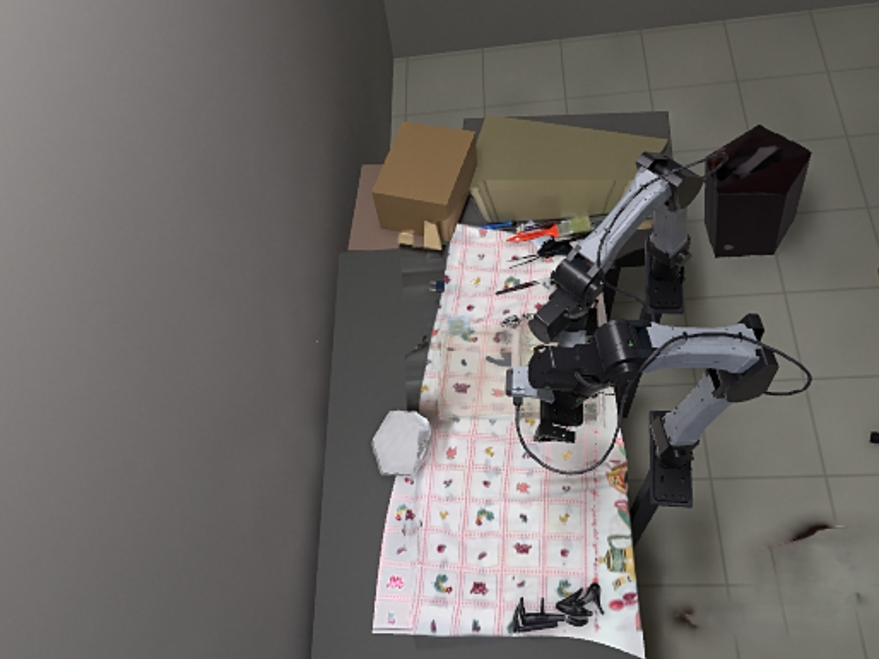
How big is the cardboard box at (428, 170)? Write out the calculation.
Actual size ≈ 27.1 cm
Opposite edges: (405, 232), (445, 126)
Size in pixels = √((445 − 405)² + (232 − 126)²) = 113 px
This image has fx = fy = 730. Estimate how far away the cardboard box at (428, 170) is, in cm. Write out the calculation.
Depth = focal length × actual size / size in pixels = 730 × 27.1 / 113 = 175.1 cm
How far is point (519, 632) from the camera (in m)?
1.41
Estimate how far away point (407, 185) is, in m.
1.74
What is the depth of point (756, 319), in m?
1.10
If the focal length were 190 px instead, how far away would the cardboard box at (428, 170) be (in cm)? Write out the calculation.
Depth = focal length × actual size / size in pixels = 190 × 27.1 / 113 = 45.6 cm
